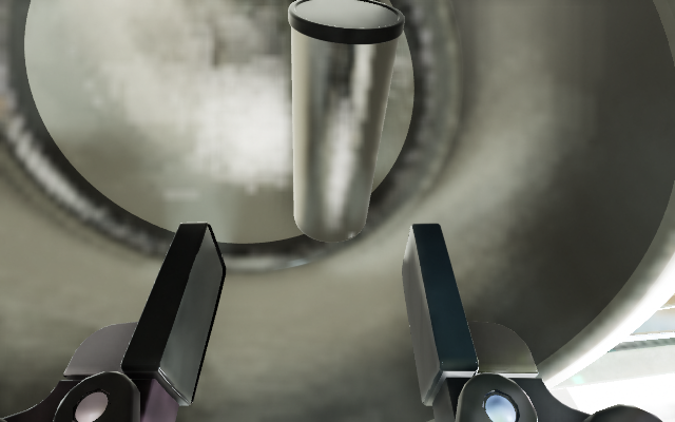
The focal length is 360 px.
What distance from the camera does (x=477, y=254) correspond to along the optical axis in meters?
0.123

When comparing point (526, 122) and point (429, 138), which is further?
point (429, 138)

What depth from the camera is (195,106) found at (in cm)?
12.8

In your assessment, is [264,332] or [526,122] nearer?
[526,122]

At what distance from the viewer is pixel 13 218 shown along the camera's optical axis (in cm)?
12.2

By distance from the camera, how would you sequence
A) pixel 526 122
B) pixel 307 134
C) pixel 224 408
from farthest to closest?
pixel 224 408 → pixel 307 134 → pixel 526 122

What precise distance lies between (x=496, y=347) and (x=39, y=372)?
5.24 inches

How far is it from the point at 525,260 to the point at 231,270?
0.135 m

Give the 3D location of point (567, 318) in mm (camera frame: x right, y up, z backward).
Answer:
(57, -26, -88)

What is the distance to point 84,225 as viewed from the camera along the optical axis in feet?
0.490

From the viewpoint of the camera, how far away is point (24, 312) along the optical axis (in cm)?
11.6

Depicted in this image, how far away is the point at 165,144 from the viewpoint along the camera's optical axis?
0.137 meters

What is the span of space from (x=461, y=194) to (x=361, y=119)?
5.2cm

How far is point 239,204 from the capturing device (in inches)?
6.41

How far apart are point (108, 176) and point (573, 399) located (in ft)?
2.046

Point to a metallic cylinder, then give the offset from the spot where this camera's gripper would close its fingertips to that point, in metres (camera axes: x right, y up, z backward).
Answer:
(331, 208), offset (0.005, 0.008, -0.031)

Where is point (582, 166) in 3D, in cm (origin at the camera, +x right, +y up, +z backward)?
(5.1, 0.9, -7.4)

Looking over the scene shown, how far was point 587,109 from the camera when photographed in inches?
2.52
